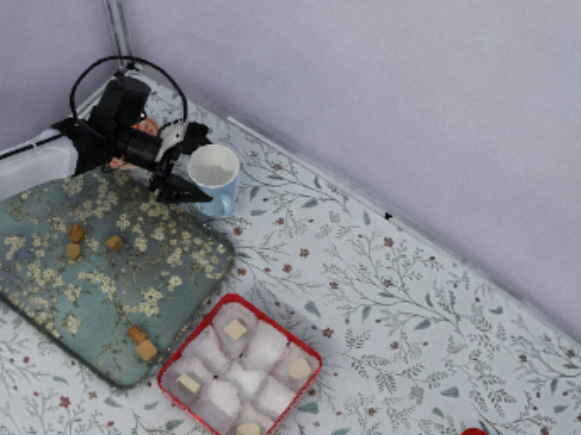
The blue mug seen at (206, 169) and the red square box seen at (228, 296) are 23 cm apart.
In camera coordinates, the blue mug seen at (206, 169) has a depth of 105 cm.
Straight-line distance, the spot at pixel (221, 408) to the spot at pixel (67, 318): 29 cm.
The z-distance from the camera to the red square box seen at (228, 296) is 95 cm.
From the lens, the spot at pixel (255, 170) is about 112 cm away.
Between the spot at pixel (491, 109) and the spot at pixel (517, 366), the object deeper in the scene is the spot at pixel (517, 366).
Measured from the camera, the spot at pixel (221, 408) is 91 cm away.
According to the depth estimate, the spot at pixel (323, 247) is 105 cm from the camera.
